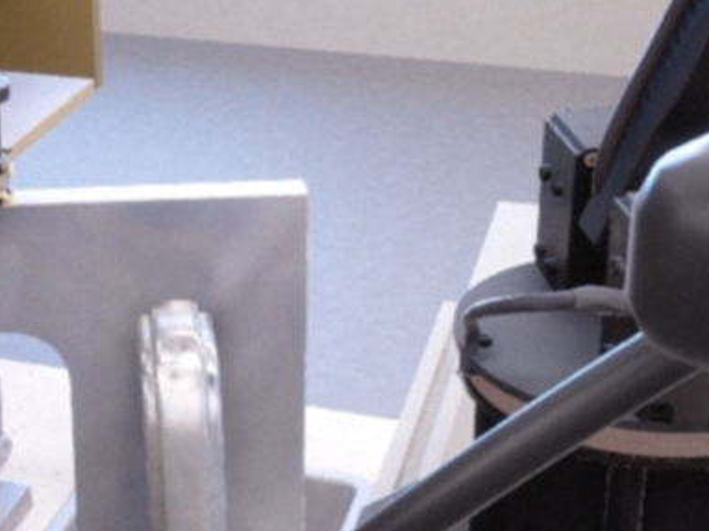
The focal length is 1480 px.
- what's the gap in depth from point (550,424) to point (704,439)
Answer in mm.
- 151 millimeters
- Any idea how far point (332,413) is from point (445,509), in mm?
- 819 millimeters
- Can you tell how far point (595,276) is from the camera, in mm?
- 418 millimeters
- Estimate the camera's range to point (613,263). Answer in mm.
- 368 millimeters
- Say the depth of point (630,248). Answer in mm.
- 192 millimeters
- What's nearer the camera in this picture, point (332,413) or point (445,509)?
- Point (445,509)
